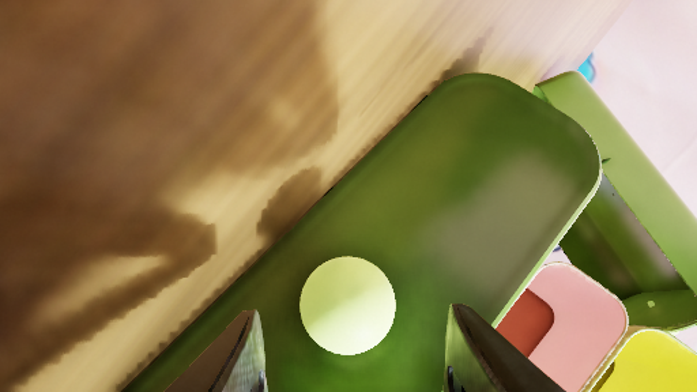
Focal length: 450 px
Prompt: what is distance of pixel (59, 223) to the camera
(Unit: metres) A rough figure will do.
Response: The camera is 0.07 metres from pixel (59, 223).

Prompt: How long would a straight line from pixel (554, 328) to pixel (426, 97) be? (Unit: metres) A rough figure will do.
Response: Somewhere around 0.41 metres.

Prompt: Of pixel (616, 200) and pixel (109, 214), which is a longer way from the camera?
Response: Pixel (616, 200) is further.

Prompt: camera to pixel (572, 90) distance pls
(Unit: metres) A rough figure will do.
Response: About 0.34 metres from the camera.

